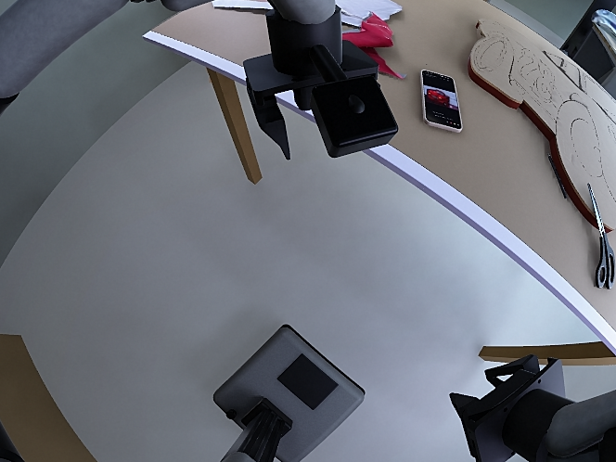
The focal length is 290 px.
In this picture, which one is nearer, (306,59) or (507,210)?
(306,59)

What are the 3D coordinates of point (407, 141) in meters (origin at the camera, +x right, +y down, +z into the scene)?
(0.173, -0.154, 0.459)

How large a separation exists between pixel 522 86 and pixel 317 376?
1177mm

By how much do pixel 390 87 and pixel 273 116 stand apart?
1.314 feet

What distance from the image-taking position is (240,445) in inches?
22.58

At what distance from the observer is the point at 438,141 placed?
1.507 ft

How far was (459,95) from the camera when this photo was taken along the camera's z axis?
504 mm

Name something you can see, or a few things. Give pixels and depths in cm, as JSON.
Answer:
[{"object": "scissors", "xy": [604, 250], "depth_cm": 35.8}, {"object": "phone", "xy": [432, 83], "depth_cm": 50.0}, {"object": "beige wavy-edged board", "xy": [609, 134], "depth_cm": 45.6}]

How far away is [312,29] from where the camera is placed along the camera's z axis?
6.24 inches

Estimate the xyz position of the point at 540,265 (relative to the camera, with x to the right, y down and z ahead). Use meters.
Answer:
(0.400, 0.065, 0.378)

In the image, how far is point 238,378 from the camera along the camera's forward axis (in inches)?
41.23

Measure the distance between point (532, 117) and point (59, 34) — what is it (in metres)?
0.784

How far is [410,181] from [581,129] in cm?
54.8

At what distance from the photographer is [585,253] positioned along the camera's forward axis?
1.244 feet

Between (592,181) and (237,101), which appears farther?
(237,101)

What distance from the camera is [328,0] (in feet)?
0.468

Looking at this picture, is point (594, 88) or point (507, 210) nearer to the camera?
point (507, 210)

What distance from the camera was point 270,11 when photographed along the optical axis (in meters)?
0.172
